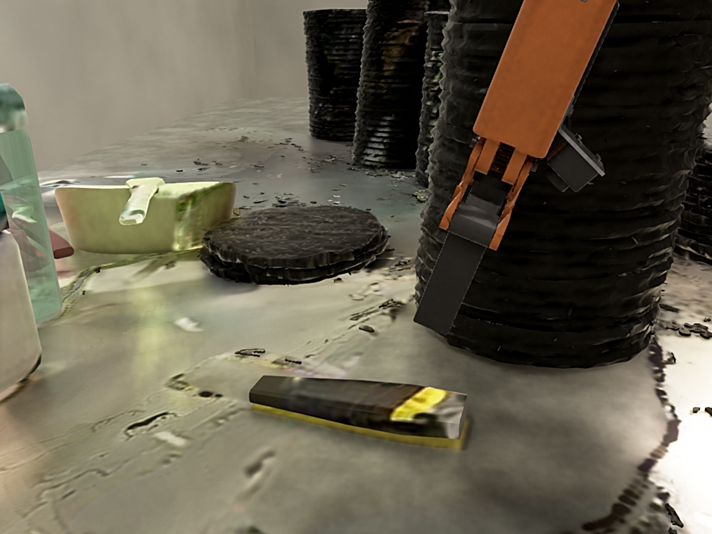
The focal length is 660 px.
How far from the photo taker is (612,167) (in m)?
0.458

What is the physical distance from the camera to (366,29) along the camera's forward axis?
1.165m

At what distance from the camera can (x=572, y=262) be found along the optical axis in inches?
19.00

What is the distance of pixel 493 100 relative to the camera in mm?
331

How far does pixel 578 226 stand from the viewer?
472mm

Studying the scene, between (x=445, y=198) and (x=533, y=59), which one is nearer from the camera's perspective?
(x=533, y=59)

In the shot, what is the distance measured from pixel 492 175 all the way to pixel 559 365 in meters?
0.207

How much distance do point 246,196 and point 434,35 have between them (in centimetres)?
38.4

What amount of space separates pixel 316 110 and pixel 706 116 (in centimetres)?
111.8

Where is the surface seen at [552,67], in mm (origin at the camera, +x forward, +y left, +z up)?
(317, -94, 96)

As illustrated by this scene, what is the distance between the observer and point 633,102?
1.448 ft

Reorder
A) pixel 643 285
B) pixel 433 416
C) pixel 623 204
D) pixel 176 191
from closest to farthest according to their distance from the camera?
pixel 433 416 < pixel 623 204 < pixel 643 285 < pixel 176 191

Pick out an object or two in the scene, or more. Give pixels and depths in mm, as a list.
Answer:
- box cutter [450, 414]: 426 mm
- large dark disc [280, 273]: 683 mm
- green dustpan [138, 221]: 610 mm

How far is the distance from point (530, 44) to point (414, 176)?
801 mm

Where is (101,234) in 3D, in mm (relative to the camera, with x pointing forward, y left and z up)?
(770, 297, 38)

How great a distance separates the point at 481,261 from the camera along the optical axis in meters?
0.508

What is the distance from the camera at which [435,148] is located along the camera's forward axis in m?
0.549

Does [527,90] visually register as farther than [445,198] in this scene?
No
